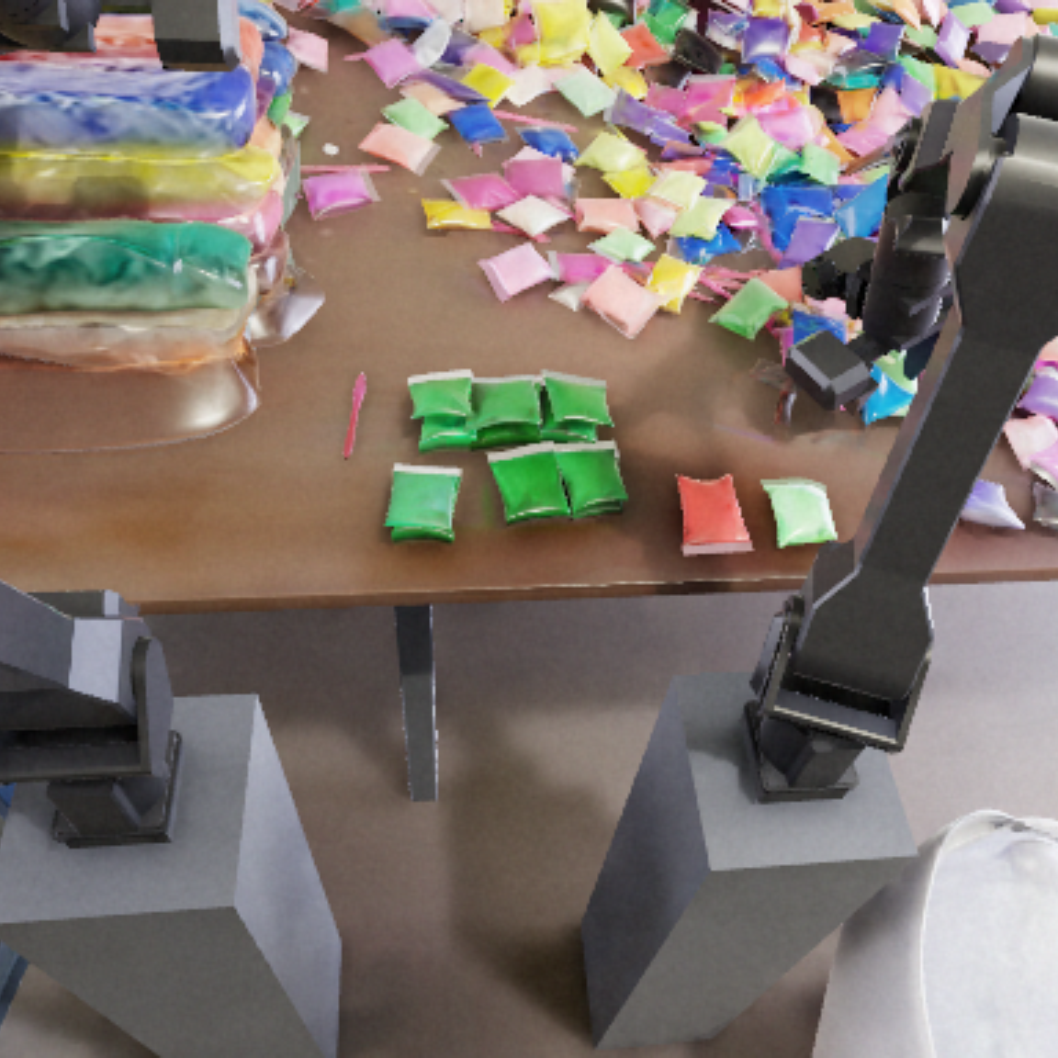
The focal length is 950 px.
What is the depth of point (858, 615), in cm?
53.0
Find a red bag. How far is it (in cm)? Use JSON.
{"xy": [714, 508], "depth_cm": 76.1}
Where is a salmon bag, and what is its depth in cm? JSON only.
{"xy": [637, 301], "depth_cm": 91.2}
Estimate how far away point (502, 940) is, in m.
1.162
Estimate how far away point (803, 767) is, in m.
0.588
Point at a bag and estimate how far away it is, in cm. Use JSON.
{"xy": [775, 89], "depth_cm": 113.2}
